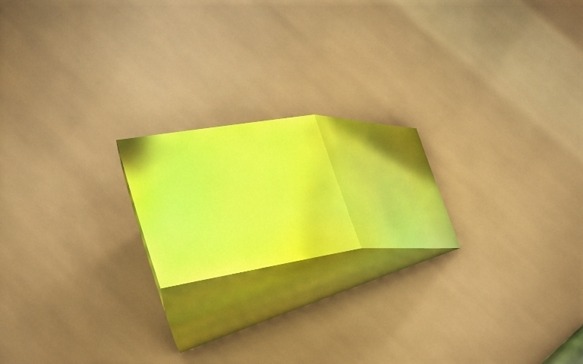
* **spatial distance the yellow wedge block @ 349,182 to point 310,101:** 2 inches.
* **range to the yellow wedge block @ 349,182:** 16 inches.
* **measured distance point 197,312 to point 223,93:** 3 inches.
